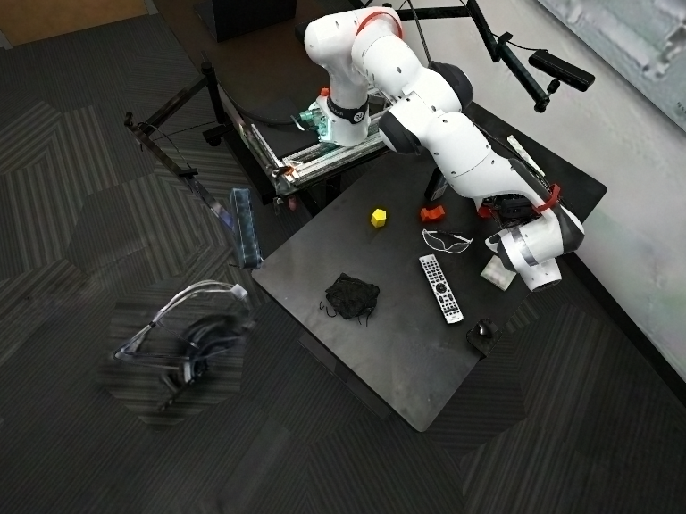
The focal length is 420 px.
- Pick the farther one: the black clamp @ <487, 331> or the clear safety glasses @ <456, 246>.
- The clear safety glasses
- Tell me how far it is between the point at <579, 398> and the black cloth bag @ <355, 294>.
- Approx. 4.5 feet
- Tell which is farther away: the white remote control @ <437, 288> or the point at <235, 506>.
- The point at <235, 506>
- I'm trying to tell which is farther from the camera, the black cloth bag @ <355, 294> or the point at <221, 131>.
- The point at <221, 131>
- Is the point at <125, 251> at less than 2.7 feet from the camera? Return a boolean.
- False
- Is the camera more than 13 feet away from the point at <579, 398>? Return a boolean.
- False
- Compared with the point at <401, 166>, is the point at <203, 468> closer to the camera? Return a boolean.
- False
